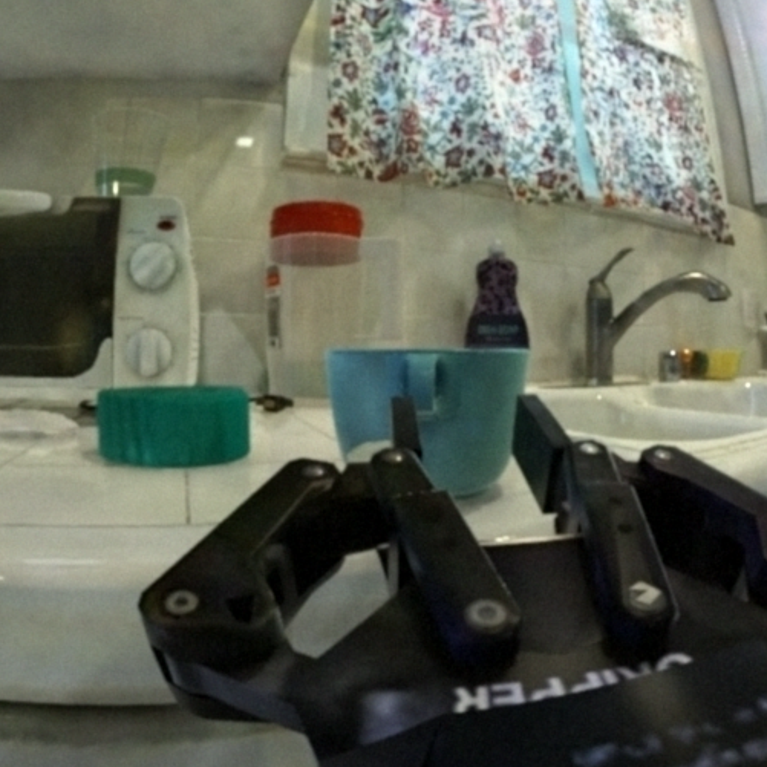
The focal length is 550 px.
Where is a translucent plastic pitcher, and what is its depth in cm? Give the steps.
Location: (303, 290)
Endpoints: (266, 319), (402, 319)
Span in pixels = 402 - 266 = 136 px
Actual span: about 16.6 cm
Depth = focal length * actual span / span in pixels = 550 * 16.6 / 136 = 67.1 cm
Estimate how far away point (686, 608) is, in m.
0.077
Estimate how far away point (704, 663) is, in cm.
4.1
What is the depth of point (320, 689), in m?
0.067
